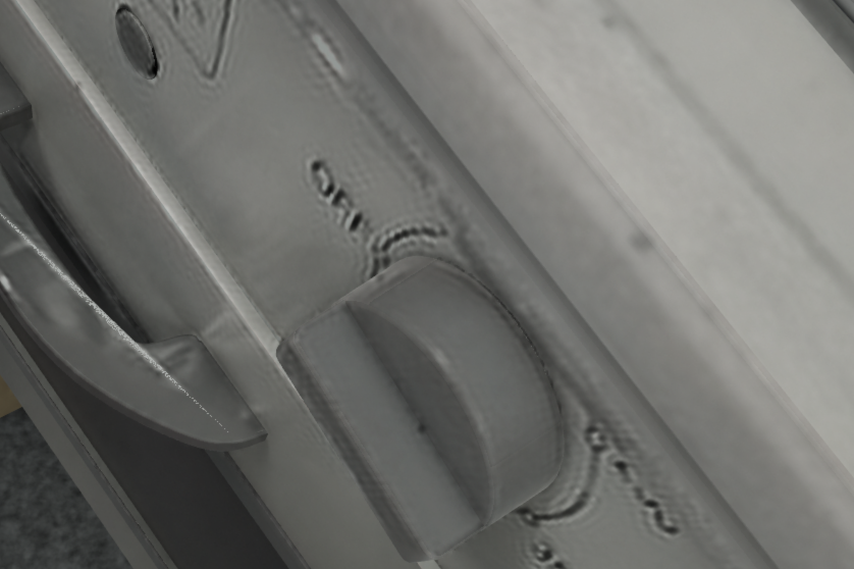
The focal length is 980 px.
Am I right that the oven knob is wider than 60mm?
[a] Yes
[b] No
b
i need the depth for the oven knob
[a] 199mm
[b] 139mm
[c] 284mm
[d] 406mm
b
